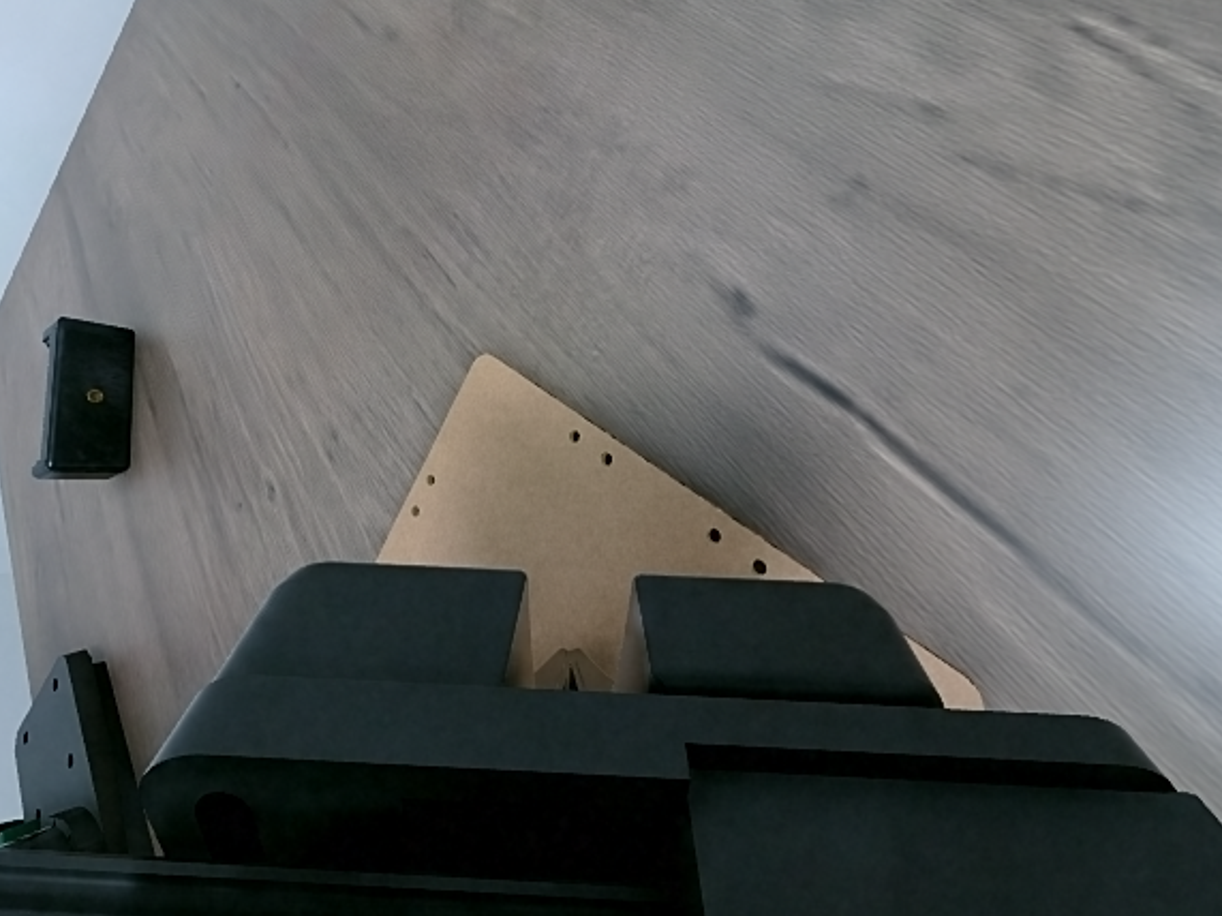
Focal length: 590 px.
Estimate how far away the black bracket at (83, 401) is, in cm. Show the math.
Physical span ≈ 8.4 cm
Edges: (79, 479), (88, 321)
Span in pixels = √((88 - 79)² + (479 - 321)²) = 158 px
Depth = focal length × physical span / span in pixels = 590 × 8.4 / 158 = 31.4 cm
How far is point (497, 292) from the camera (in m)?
0.191
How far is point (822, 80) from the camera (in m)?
0.144
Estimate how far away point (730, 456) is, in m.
0.142
